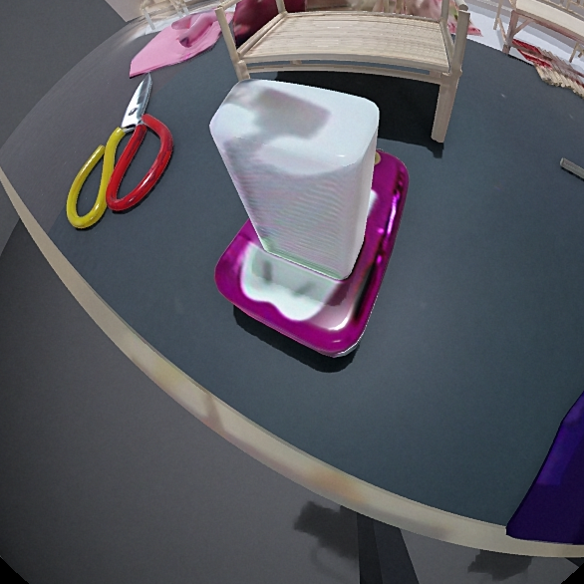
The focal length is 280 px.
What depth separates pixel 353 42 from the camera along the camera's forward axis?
0.117m

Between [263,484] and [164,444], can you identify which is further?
[164,444]

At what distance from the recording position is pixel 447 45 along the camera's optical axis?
100mm

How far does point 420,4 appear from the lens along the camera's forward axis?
0.554 ft

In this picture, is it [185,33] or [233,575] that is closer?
[185,33]

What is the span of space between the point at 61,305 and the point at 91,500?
0.966 metres

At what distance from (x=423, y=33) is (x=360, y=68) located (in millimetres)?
62

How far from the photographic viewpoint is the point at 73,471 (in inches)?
33.16

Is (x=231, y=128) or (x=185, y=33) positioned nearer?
(x=231, y=128)

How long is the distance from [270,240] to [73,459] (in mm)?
1484

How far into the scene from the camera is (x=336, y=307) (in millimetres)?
94

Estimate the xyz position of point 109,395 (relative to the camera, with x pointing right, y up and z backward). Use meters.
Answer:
(-0.734, -0.429, -0.928)

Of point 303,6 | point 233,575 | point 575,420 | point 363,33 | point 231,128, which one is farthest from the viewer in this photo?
point 233,575

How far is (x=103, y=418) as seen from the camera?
0.902 m

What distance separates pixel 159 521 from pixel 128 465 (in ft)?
0.819

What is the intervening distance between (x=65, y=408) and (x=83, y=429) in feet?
0.526

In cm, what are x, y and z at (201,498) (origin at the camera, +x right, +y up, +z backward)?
(-30.5, -71.0, -75.5)

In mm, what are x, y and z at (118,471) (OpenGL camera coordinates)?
(-686, -730, -822)

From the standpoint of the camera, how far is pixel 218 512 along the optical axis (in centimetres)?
73.2

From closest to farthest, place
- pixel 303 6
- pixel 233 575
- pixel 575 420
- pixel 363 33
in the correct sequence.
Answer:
pixel 575 420 < pixel 363 33 < pixel 303 6 < pixel 233 575

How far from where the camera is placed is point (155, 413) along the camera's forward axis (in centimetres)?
87.7

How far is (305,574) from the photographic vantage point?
61.2cm

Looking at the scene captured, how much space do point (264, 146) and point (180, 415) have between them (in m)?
1.001
